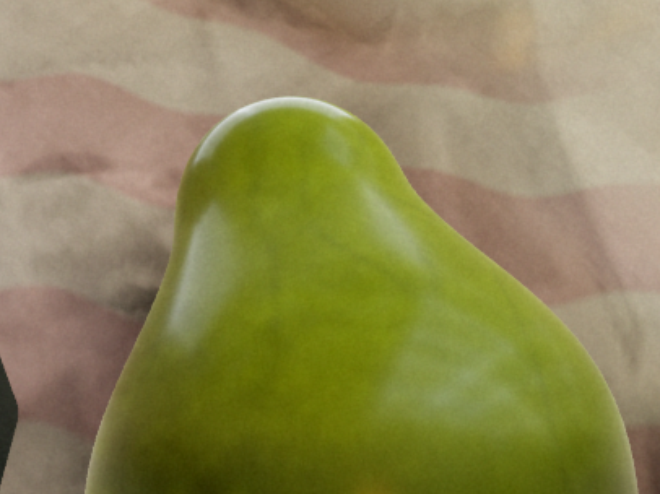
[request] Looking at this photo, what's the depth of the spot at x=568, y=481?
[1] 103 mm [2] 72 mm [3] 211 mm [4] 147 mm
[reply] [1]
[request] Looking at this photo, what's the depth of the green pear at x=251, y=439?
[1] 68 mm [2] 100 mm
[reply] [2]
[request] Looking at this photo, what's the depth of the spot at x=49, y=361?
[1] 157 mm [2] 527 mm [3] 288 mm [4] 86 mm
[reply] [1]
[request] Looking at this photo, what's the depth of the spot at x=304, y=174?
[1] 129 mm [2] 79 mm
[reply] [1]
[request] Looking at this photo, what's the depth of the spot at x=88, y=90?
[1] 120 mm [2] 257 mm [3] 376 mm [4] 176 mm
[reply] [4]
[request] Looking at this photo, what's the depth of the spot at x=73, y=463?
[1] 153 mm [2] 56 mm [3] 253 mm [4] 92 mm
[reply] [1]
